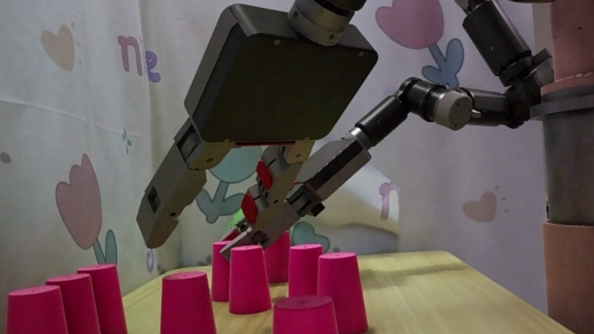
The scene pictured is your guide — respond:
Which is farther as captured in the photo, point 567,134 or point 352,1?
point 567,134

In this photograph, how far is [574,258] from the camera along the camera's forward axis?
1.875 ft

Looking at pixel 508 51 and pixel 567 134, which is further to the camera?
pixel 508 51

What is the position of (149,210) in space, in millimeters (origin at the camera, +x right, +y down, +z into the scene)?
(-141, 42, 513)

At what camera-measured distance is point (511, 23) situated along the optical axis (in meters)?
0.955

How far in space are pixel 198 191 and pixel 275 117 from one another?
10.6cm

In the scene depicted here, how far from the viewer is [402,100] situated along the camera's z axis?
34.45 inches

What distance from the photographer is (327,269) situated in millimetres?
565

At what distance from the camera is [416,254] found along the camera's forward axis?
106.9cm

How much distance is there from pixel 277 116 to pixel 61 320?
0.287 metres

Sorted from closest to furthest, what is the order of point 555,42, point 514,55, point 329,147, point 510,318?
point 510,318 → point 555,42 → point 329,147 → point 514,55

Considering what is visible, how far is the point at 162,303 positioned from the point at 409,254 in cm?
67.2

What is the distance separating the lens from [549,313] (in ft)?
2.049

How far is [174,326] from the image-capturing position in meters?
0.505

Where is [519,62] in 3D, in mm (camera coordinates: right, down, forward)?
(413, -195, 929)

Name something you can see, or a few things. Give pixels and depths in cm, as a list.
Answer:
- pink cup (308, 331): 35.1 cm

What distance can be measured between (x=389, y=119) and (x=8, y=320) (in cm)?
59.3

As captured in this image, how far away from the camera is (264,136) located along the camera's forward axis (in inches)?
18.60
